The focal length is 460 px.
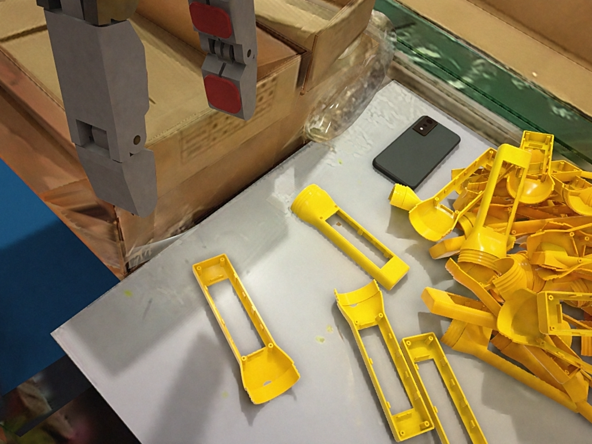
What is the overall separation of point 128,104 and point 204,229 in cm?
32.1

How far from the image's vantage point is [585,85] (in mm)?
791

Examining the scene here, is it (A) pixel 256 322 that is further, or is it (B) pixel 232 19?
(A) pixel 256 322

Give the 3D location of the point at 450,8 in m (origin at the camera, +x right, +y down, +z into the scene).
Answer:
(0.295, -0.408, 0.871)

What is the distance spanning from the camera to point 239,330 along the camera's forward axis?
48.3cm

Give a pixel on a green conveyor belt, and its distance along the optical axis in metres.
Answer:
(521, 97), 0.738 metres

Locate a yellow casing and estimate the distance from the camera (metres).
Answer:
(404, 426), 0.452 metres

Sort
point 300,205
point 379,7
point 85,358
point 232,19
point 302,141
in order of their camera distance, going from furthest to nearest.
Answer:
point 379,7 → point 302,141 → point 300,205 → point 85,358 → point 232,19

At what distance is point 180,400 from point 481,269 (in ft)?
1.19

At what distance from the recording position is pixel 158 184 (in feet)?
1.39

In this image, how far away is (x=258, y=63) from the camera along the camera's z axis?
526mm

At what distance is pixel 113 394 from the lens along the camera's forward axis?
16.76 inches

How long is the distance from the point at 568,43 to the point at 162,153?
31.29 inches

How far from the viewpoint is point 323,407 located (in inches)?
17.79

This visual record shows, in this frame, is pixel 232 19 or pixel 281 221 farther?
pixel 281 221

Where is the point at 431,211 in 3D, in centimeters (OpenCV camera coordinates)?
(17.1, -1.3, 57.4)

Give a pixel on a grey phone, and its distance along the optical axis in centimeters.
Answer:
(420, 159), 67.4 centimeters

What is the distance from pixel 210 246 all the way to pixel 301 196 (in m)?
0.13

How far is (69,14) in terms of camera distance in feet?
0.69

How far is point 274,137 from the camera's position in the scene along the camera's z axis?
1.952 feet
